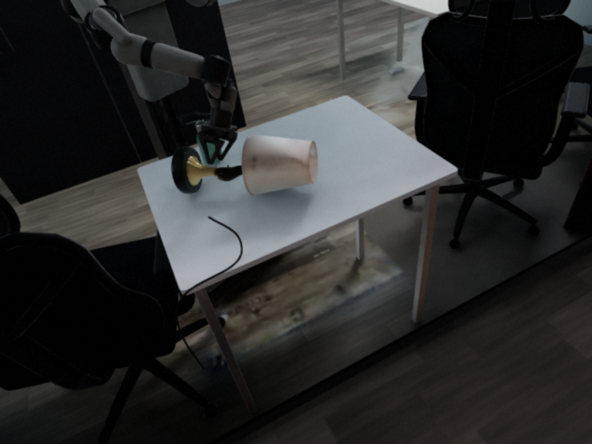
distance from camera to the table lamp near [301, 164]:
1.04 metres
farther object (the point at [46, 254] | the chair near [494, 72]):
the chair near [494, 72]
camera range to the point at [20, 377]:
1.13 metres
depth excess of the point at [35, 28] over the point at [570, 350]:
0.65 metres
